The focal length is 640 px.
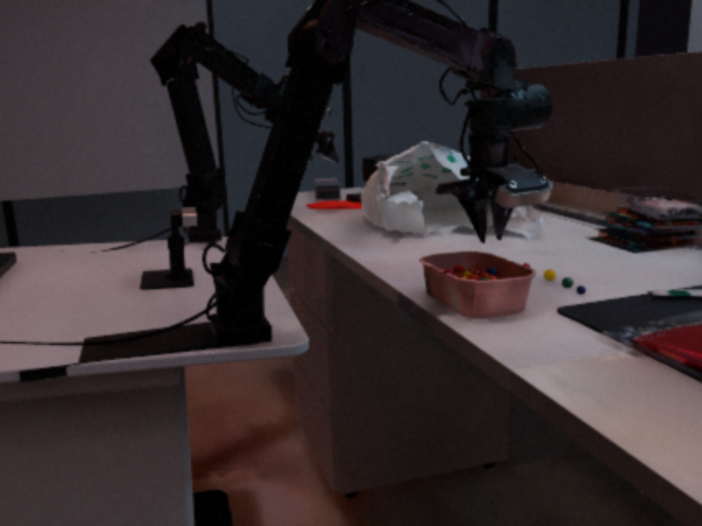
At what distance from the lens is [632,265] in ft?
3.52

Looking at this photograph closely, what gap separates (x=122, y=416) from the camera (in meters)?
0.89

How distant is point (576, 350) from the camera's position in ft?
2.40

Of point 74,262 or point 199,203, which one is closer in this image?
point 74,262

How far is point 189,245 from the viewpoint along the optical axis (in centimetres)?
132.7

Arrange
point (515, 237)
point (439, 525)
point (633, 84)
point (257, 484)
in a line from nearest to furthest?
1. point (515, 237)
2. point (633, 84)
3. point (439, 525)
4. point (257, 484)

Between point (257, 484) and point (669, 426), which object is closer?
point (669, 426)

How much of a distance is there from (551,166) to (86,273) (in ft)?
3.96

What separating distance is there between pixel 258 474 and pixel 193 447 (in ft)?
0.89

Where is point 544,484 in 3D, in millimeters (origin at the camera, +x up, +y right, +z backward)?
(-599, 524, -1755)

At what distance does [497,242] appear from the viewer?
1.26 metres

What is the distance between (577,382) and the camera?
0.65 metres

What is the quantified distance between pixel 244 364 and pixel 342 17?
2.01m

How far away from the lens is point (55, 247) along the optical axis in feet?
4.28

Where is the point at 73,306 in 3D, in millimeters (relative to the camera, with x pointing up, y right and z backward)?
(-64, -409, -923)

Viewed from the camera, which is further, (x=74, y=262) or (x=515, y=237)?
(x=515, y=237)

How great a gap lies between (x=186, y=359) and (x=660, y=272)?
2.440 ft

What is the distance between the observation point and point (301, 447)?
1.95m

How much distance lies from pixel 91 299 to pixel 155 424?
0.707 ft

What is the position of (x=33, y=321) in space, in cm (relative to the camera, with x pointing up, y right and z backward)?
(-8.0, -43.5, -85.8)

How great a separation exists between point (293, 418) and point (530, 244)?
1183mm

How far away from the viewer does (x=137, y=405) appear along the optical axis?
89.2 cm

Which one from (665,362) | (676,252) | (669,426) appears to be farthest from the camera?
(676,252)
